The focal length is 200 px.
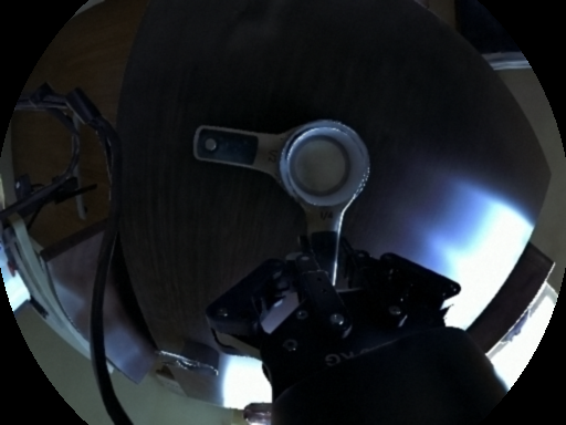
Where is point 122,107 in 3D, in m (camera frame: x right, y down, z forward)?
(-0.180, -0.117, 0.148)

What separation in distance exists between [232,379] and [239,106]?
0.619 meters

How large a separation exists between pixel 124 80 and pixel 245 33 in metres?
0.144

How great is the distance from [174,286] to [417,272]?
29.2 centimetres

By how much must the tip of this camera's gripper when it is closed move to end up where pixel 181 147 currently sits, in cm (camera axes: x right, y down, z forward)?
(-13.2, -9.2, 0.4)

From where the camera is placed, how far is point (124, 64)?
0.652 m

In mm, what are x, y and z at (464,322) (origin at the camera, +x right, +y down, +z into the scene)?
(542, 328, 346)

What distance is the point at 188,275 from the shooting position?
0.776 ft

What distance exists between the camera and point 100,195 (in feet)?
3.195

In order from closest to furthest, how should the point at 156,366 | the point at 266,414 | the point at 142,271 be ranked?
1. the point at 142,271
2. the point at 266,414
3. the point at 156,366

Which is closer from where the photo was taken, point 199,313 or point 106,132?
point 106,132

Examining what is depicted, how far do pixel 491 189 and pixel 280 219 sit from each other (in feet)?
1.089

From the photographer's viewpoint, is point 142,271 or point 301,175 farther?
point 142,271

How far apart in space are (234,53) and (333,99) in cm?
10.0

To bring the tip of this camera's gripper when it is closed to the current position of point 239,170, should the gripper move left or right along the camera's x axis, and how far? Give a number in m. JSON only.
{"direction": "left", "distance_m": 0.074}

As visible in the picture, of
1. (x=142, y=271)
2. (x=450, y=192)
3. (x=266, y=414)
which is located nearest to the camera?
(x=450, y=192)

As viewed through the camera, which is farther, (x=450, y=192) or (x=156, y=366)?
(x=156, y=366)

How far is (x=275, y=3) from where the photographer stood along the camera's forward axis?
11.3 centimetres

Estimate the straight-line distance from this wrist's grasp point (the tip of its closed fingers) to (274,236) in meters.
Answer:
0.060

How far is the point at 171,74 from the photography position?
0.140 m

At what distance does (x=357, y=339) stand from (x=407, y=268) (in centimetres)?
6.2

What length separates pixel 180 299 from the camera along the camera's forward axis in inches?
10.19

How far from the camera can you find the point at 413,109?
0.154 meters

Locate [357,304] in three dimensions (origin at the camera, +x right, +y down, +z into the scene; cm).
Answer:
(3.4, 4.2, 8.0)

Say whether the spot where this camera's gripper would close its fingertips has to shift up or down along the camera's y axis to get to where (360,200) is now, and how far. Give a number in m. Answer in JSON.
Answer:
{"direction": "up", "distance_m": 0.040}

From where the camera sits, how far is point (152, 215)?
0.201m

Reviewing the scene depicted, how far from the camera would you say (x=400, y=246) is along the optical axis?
0.720ft
